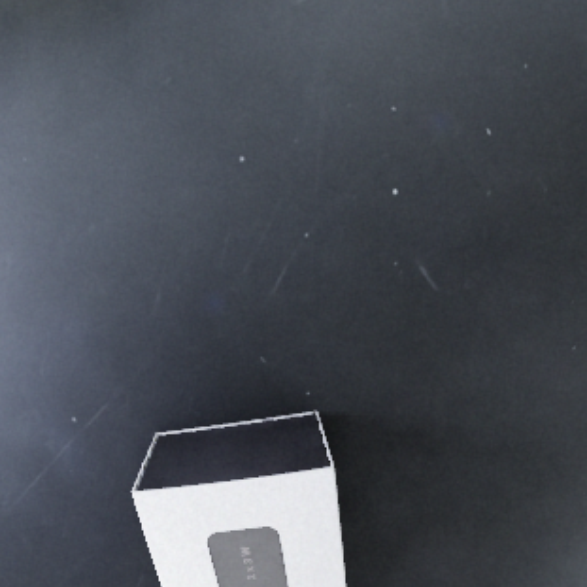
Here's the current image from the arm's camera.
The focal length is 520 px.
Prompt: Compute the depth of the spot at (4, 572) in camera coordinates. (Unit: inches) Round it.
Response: 8 inches.

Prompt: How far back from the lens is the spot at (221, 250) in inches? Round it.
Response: 7 inches.

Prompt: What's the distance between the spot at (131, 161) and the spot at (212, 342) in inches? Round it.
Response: 3 inches.

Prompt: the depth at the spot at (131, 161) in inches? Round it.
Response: 7 inches.

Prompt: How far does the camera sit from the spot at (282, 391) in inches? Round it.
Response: 8 inches.

